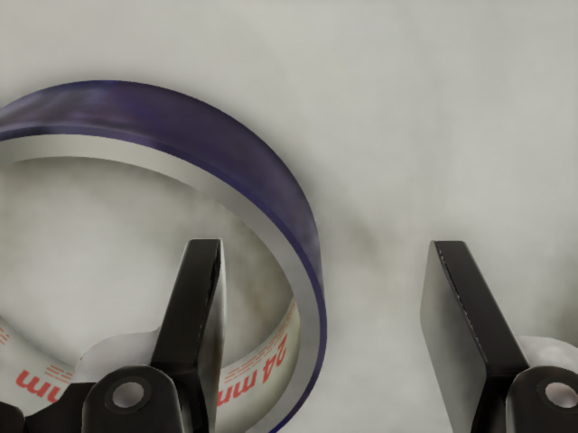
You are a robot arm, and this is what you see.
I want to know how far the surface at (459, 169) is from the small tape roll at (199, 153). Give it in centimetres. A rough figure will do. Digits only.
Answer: 6
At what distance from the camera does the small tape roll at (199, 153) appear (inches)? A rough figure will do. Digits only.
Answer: 4
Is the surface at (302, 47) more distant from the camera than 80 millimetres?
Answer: yes
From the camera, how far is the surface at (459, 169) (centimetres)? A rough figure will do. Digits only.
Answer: 12
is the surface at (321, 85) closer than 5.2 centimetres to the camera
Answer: no
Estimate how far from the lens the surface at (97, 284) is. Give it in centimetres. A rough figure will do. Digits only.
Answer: 13
